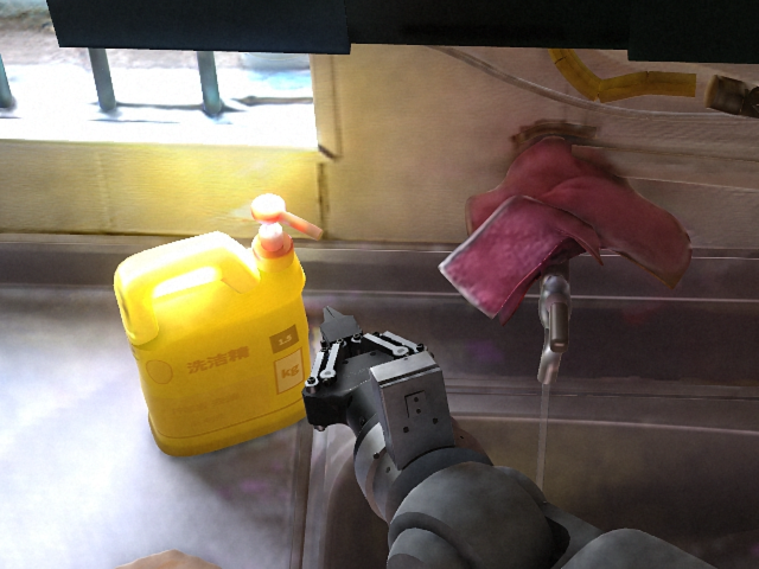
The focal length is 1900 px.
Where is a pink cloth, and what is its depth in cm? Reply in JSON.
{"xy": [543, 213], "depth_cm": 147.4}
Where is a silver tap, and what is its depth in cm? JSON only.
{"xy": [550, 365], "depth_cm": 147.1}
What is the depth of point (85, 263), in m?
1.71
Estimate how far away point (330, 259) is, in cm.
168.6
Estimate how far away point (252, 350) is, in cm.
153.5
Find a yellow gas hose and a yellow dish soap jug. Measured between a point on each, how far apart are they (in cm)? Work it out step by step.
Yellow gas hose: pixel (580, 78), depth ≈ 142.4 cm
Yellow dish soap jug: pixel (204, 377), depth ≈ 153.9 cm
Difference in the image plane ≈ 37.1 cm
Depth difference = 153.9 - 142.4 = 11.5 cm
Distance = √(difference in the image plane² + depth difference²) = √(37.1² + 11.5²) = 38.8 cm
